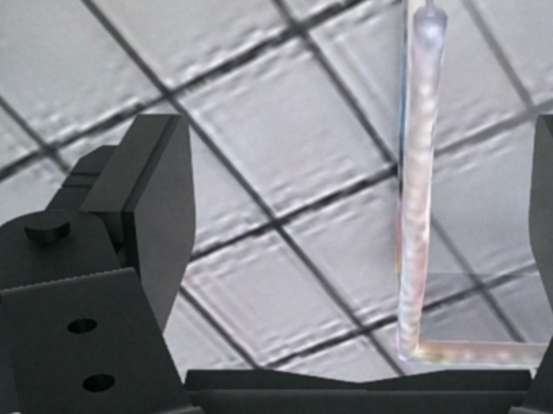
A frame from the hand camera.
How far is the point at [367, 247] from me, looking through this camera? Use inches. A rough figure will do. approx. 11 inches
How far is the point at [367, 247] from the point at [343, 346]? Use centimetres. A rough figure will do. approx. 4 centimetres
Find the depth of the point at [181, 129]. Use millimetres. approx. 154 millimetres
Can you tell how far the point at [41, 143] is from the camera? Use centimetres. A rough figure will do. approx. 28 centimetres
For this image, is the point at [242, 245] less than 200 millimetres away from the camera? no
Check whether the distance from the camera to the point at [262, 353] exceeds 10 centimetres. yes
